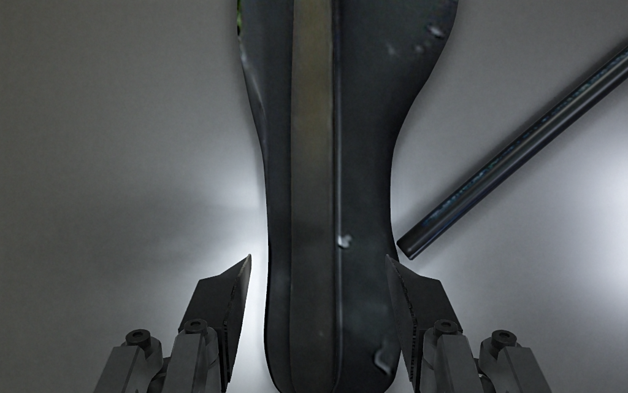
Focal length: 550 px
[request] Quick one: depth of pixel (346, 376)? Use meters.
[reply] 0.237 m
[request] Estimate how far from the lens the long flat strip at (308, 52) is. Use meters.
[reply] 0.217 m
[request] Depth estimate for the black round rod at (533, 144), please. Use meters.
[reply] 0.218 m
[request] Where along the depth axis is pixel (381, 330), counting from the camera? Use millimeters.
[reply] 232 mm
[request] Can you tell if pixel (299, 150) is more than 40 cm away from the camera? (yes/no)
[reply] no
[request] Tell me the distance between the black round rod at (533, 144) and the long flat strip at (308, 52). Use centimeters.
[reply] 9.6 cm
